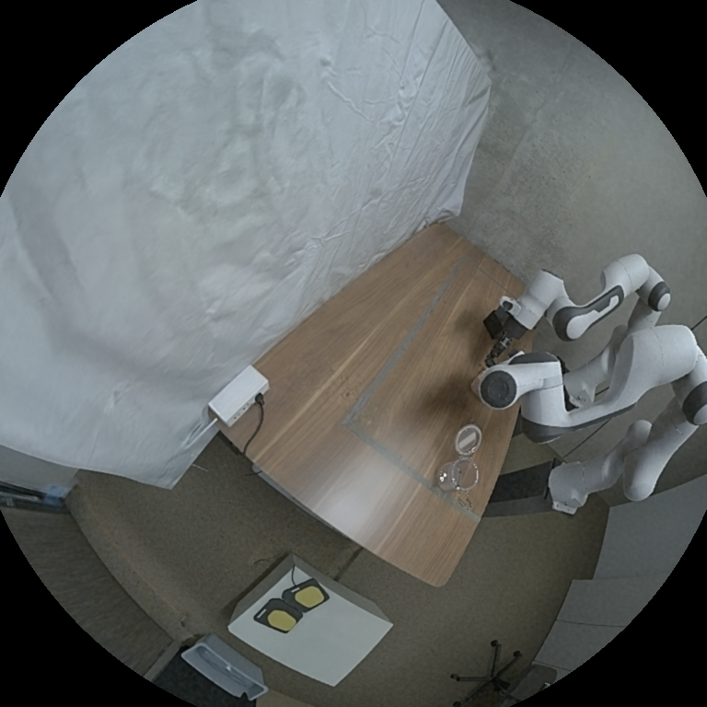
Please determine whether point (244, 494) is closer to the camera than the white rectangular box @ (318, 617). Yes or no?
no
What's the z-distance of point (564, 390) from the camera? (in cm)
The camera's distance to point (564, 390) comes out to 90.1 centimeters.
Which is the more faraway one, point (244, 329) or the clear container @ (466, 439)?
Comparing how far point (244, 329) and the clear container @ (466, 439) are from the camera, the farther is the clear container @ (466, 439).
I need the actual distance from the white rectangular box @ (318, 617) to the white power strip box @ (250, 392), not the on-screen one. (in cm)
The real-world distance between the white rectangular box @ (318, 617) and the white power strip box @ (250, 392) is approximately 101.8 centimeters.
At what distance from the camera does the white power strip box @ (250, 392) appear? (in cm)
The estimated depth of the white power strip box @ (250, 392) from the camera is 56.0 centimeters.
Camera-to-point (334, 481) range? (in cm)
Point (334, 481) has a depth from the camera of 55.0 centimeters.
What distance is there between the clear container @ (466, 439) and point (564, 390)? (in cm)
The straight-line distance between the clear container @ (466, 439) and point (564, 390) is 71.5 centimeters.
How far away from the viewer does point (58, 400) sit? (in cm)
Relative to the camera, point (58, 400) sits at a depth of 15.3 centimeters.
